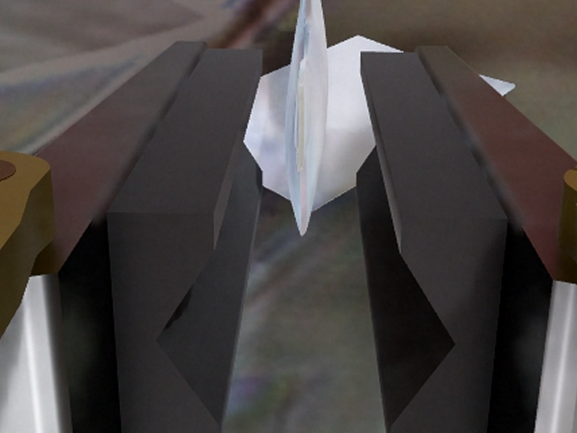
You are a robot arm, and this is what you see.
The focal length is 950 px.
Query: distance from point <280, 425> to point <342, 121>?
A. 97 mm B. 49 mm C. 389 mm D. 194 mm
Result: B
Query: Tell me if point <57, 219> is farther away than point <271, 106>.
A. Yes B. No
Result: B
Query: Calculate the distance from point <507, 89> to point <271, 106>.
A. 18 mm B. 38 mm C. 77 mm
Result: B
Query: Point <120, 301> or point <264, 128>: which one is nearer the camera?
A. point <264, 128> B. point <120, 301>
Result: B
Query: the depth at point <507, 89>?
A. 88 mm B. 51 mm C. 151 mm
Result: C
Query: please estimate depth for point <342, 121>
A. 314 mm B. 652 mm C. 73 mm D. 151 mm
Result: D
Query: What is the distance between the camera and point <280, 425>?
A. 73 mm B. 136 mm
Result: B
